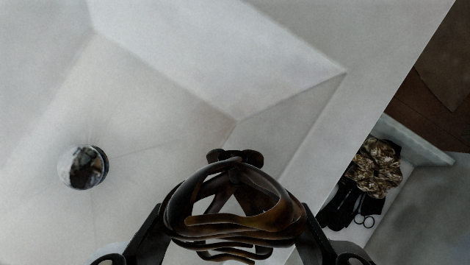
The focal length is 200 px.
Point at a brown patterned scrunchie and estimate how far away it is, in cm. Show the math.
Pixel: (369, 171)
Edge pixels: (360, 189), (393, 150)
Apparent size = √((393 − 360)² + (189 − 150)²) = 51 px
True size ≈ 10.2 cm
Distance from the camera = focal length × true size ÷ apparent size = 200 × 10.2 ÷ 51 = 40.0 cm
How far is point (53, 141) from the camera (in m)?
0.305
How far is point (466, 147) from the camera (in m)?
1.089
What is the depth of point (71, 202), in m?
0.309
